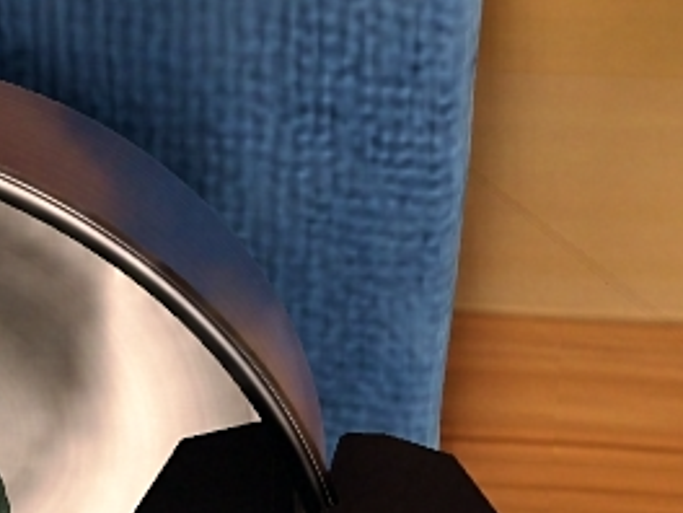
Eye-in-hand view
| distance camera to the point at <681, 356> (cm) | 19.0 |
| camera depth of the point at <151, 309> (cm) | 16.8 |
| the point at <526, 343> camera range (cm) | 19.1 |
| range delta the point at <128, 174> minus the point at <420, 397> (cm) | -3.6 |
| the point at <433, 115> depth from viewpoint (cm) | 17.1 |
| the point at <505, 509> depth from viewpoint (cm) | 20.1 |
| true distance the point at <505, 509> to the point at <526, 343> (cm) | 2.3 |
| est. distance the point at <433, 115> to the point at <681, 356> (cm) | 4.4 |
